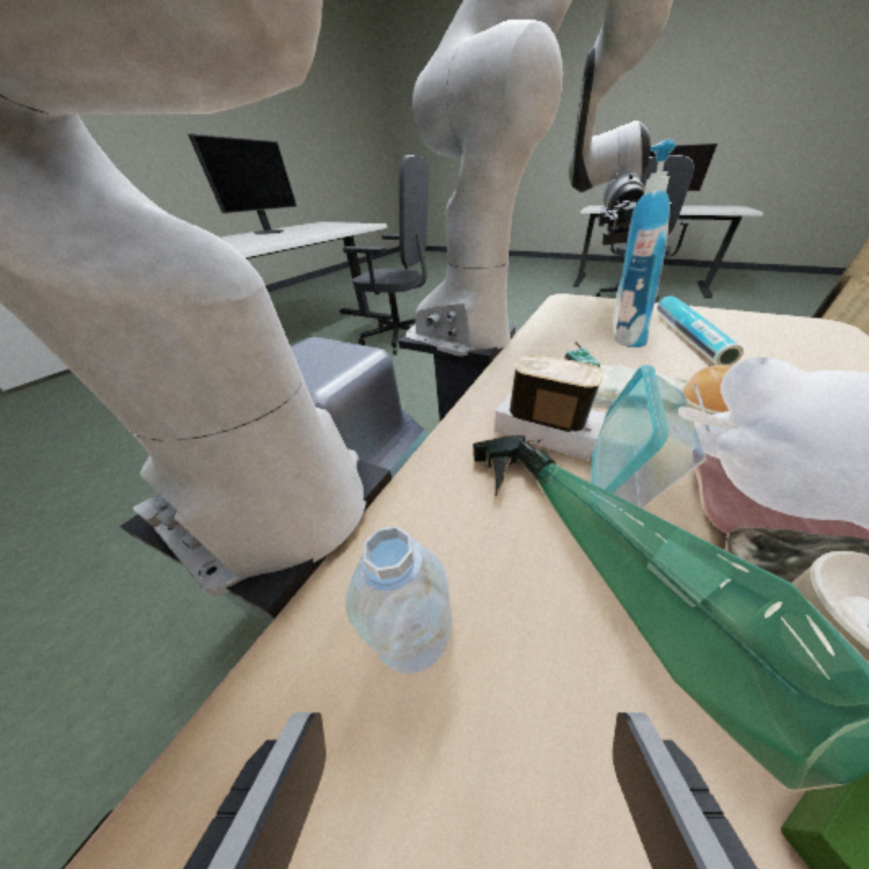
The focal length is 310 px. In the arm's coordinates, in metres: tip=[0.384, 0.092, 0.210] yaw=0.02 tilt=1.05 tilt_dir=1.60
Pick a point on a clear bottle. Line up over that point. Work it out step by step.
Clear bottle: pixel (397, 599)
Spot straight below the gripper: (471, 752)
Error right in the picture ≈ -0.036 m
Error up in the picture ≈ 0.049 m
Picture right, in the arm's axes = (cos(yaw), sin(yaw)) = (cos(0.02), sin(0.02)) = (1.000, 0.020)
Picture up, in the arm's axes = (-sin(yaw), cos(yaw)) = (-0.020, 1.000)
Move = error right * picture right + error up * picture up = -0.036 * (1.000, 0.020) + 0.049 * (-0.020, 1.000) = (-0.037, 0.048) m
New position = tip + move = (0.384, 0.092) + (-0.037, 0.048) = (0.347, 0.140) m
Length of the move = sqrt((-0.037)^2 + 0.048^2) = 0.061 m
Already lined up (within 0.02 m)? 0.061 >= 0.02, so no
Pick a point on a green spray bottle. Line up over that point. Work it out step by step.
Green spray bottle: pixel (757, 692)
Spot straight below the gripper: (471, 752)
Error right in the picture ≈ 0.146 m
Error up in the picture ≈ 0.017 m
Picture right, in the arm's axes = (cos(yaw), sin(yaw)) = (cos(0.02), sin(0.02)) = (1.000, 0.020)
Picture up, in the arm's axes = (-sin(yaw), cos(yaw)) = (-0.020, 1.000)
Move = error right * picture right + error up * picture up = 0.146 * (1.000, 0.020) + 0.017 * (-0.020, 1.000) = (0.146, 0.020) m
New position = tip + move = (0.384, 0.092) + (0.146, 0.020) = (0.530, 0.112) m
Length of the move = sqrt(0.146^2 + 0.020^2) = 0.147 m
Already lined up (within 0.02 m)? 0.147 >= 0.02, so no
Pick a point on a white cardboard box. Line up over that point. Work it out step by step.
White cardboard box: pixel (579, 441)
Spot straight below the gripper: (471, 752)
Error right in the picture ≈ 0.134 m
Error up in the picture ≈ 0.267 m
Picture right, in the arm's axes = (cos(yaw), sin(yaw)) = (cos(0.02), sin(0.02)) = (1.000, 0.020)
Picture up, in the arm's axes = (-sin(yaw), cos(yaw)) = (-0.020, 1.000)
Move = error right * picture right + error up * picture up = 0.134 * (1.000, 0.020) + 0.267 * (-0.020, 1.000) = (0.129, 0.270) m
New position = tip + move = (0.384, 0.092) + (0.129, 0.270) = (0.513, 0.362) m
Length of the move = sqrt(0.129^2 + 0.270^2) = 0.299 m
Already lined up (within 0.02 m)? 0.299 >= 0.02, so no
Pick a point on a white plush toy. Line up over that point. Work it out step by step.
White plush toy: pixel (819, 426)
Spot straight below the gripper: (471, 752)
Error right in the picture ≈ 0.253 m
Error up in the picture ≈ 0.160 m
Picture right, in the arm's axes = (cos(yaw), sin(yaw)) = (cos(0.02), sin(0.02)) = (1.000, 0.020)
Picture up, in the arm's axes = (-sin(yaw), cos(yaw)) = (-0.020, 1.000)
Move = error right * picture right + error up * picture up = 0.253 * (1.000, 0.020) + 0.160 * (-0.020, 1.000) = (0.250, 0.165) m
New position = tip + move = (0.384, 0.092) + (0.250, 0.165) = (0.634, 0.257) m
Length of the move = sqrt(0.250^2 + 0.165^2) = 0.300 m
Already lined up (within 0.02 m)? 0.300 >= 0.02, so no
